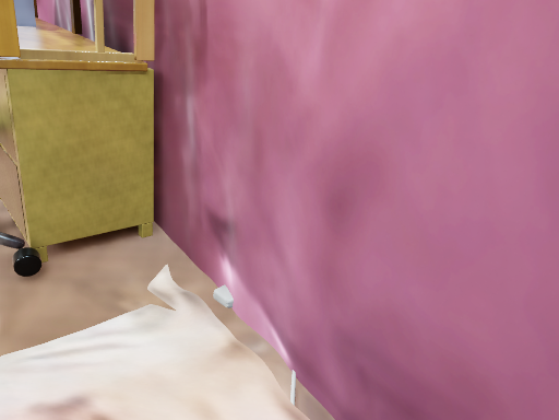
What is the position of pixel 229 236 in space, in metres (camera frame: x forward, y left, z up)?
(0.760, 0.087, -0.047)

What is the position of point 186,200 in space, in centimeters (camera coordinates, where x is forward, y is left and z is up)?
(87.6, 18.9, 1.9)

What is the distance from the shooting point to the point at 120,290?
2.596ft

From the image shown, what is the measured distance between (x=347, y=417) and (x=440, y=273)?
27.1 centimetres

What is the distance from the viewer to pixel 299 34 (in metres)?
0.521

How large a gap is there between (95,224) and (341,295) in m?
0.566

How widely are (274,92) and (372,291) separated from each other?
28.9 cm

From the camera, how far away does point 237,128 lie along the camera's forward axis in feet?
2.240

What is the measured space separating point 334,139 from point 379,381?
0.936 feet

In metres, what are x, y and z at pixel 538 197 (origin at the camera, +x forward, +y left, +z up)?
(0.331, -0.199, 0.010)

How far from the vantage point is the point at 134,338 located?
14.02 inches

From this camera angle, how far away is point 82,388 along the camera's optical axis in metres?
0.284

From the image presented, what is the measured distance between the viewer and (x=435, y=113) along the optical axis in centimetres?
39.3

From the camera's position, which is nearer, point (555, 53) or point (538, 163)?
point (555, 53)

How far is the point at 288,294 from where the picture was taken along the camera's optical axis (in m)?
0.637

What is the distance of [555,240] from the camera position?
328 millimetres

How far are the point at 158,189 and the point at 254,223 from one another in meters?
0.395

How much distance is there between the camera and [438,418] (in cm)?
44.7

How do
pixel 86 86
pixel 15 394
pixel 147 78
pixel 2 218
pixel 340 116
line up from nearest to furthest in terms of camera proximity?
pixel 15 394 → pixel 340 116 → pixel 86 86 → pixel 147 78 → pixel 2 218

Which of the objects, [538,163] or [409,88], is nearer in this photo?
[538,163]

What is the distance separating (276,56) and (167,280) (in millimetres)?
320

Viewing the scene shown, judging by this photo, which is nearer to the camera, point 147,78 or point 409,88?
point 409,88

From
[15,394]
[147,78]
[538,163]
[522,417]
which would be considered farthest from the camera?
[147,78]
